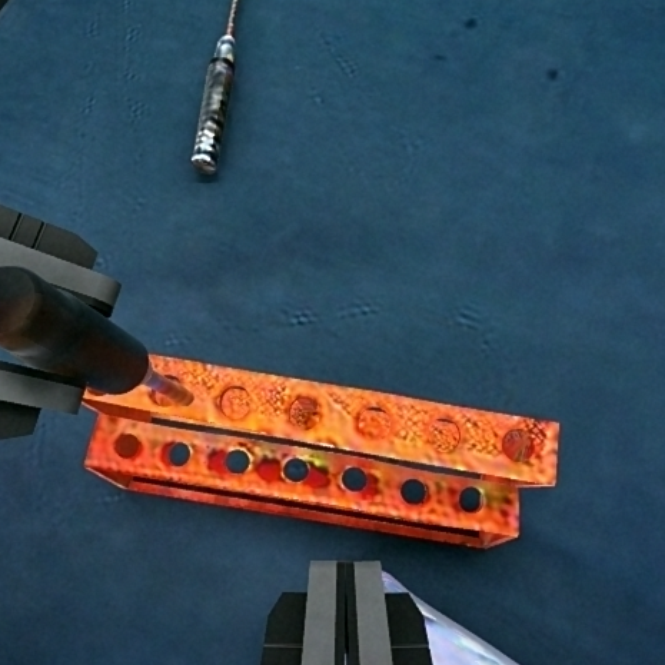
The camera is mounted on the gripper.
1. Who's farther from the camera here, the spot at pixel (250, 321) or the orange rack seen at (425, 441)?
the spot at pixel (250, 321)
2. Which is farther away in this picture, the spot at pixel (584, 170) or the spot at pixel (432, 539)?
the spot at pixel (584, 170)
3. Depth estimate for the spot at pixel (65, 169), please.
326mm
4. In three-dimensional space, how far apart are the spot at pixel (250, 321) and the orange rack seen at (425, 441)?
139mm
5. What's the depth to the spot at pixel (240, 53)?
342mm
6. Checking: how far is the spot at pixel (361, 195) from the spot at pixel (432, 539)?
191mm
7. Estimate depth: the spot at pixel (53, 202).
321mm
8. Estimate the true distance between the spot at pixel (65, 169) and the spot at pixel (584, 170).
310mm
